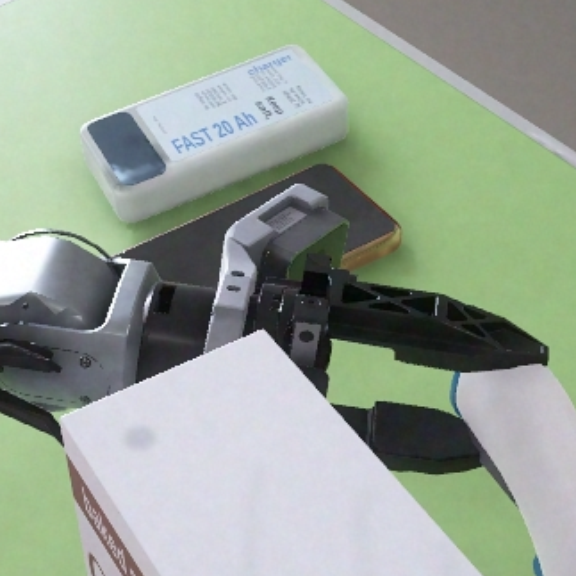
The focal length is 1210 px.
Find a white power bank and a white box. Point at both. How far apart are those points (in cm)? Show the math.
White power bank: at (186, 131), depth ≈ 68.1 cm
White box: at (243, 539), depth ≈ 31.4 cm
Difference across the image ≈ 19.5 cm
Depth difference = 68.1 - 31.4 = 36.7 cm
Distance = √(difference across the image² + depth difference²) = √(19.5² + 36.7²) = 41.6 cm
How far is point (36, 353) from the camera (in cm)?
42.7
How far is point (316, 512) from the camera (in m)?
0.318
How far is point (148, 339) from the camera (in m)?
0.432
